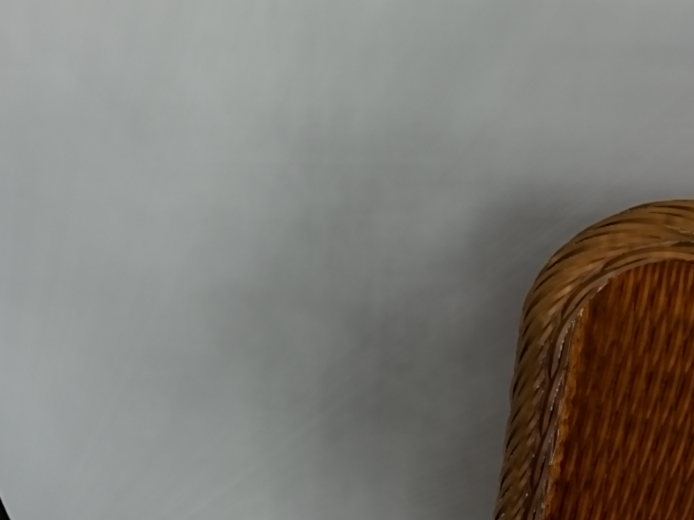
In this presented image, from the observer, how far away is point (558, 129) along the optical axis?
19.4cm

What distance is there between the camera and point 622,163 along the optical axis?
0.616ft

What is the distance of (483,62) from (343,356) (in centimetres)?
15.7

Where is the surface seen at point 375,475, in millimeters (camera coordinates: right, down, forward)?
(16, 120, 277)

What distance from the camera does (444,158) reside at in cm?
21.6

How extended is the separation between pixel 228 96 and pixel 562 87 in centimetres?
15.4

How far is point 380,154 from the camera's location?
0.747ft

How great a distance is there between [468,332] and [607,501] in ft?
0.312

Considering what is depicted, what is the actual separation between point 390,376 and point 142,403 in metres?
0.177

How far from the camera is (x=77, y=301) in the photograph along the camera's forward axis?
0.335 meters

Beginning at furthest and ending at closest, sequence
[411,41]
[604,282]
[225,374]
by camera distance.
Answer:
1. [225,374]
2. [411,41]
3. [604,282]

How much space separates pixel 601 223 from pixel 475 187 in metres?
0.103

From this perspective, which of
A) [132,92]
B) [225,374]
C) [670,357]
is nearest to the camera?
[670,357]

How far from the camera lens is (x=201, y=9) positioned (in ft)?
0.804

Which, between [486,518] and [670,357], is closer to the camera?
[670,357]

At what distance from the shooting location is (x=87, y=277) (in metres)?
0.326

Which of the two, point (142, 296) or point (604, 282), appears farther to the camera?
point (142, 296)

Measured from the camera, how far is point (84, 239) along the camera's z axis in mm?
318

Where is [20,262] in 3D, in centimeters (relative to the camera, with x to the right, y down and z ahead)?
(-20.9, 0.2, 34.7)

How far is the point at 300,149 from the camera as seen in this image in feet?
0.798

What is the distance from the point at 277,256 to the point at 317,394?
3.15 inches

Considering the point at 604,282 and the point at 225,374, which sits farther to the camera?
the point at 225,374

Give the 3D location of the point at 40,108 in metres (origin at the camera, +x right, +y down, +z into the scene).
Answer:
(-0.172, -0.086, 0.303)
